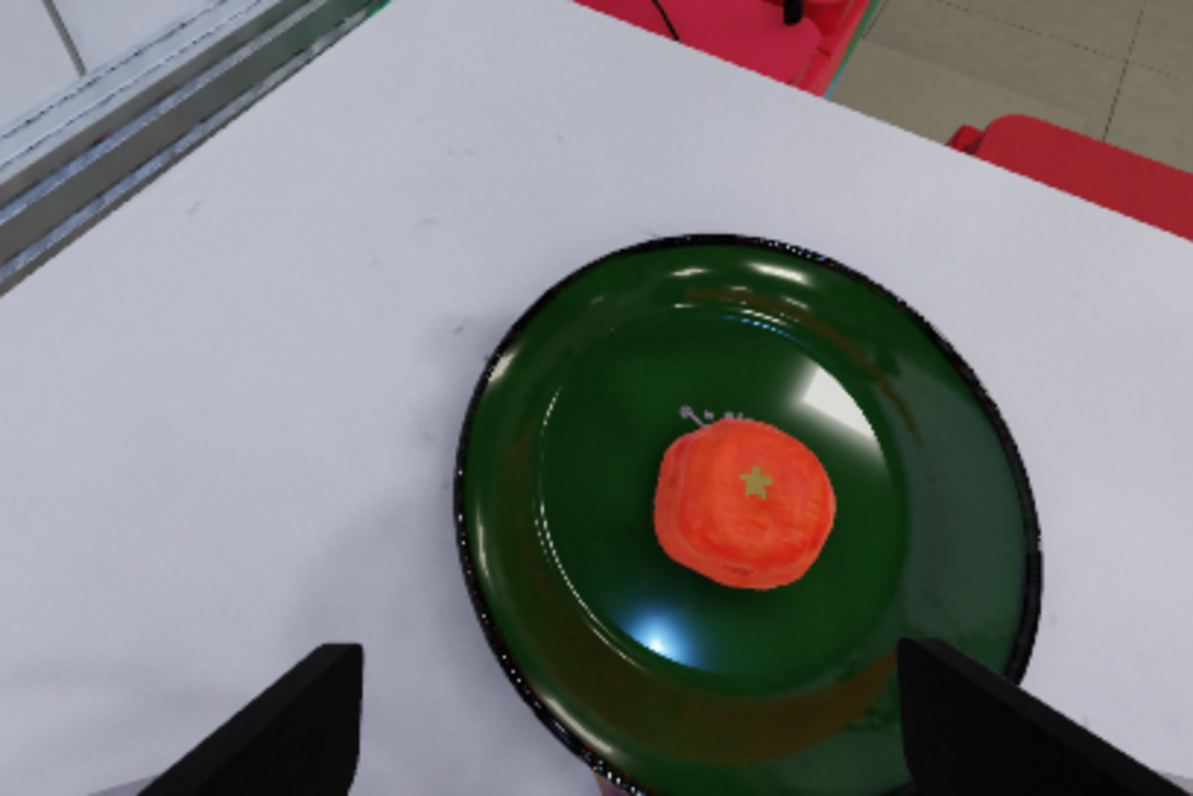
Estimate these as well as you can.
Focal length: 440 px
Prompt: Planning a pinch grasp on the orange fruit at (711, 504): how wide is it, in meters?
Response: 0.065

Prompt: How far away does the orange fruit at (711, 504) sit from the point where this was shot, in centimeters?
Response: 14.5

